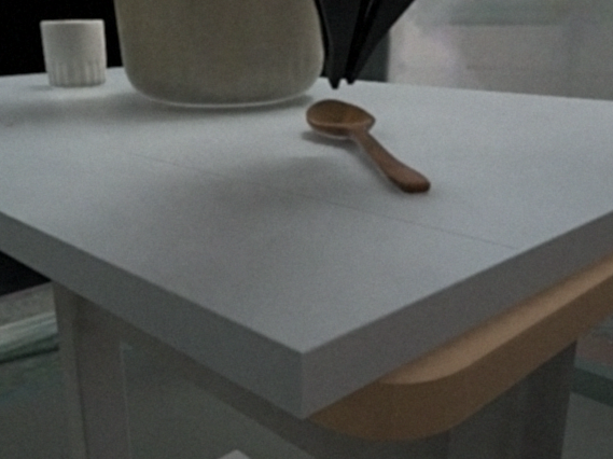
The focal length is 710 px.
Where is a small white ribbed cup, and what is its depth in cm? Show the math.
Pixel: (75, 70)
Edges: (71, 20), (76, 88)
Apparent size = sqrt((76 - 71)**2 + (88 - 20)**2) = 68 px
Actual size ~ 6.9 cm
Depth = focal length * actual size / apparent size = 710 * 6.9 / 68 = 72.0 cm
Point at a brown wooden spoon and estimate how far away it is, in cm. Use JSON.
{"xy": [329, 113], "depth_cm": 47.0}
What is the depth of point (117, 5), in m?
0.58
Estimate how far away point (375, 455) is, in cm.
56.5
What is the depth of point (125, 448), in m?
1.01
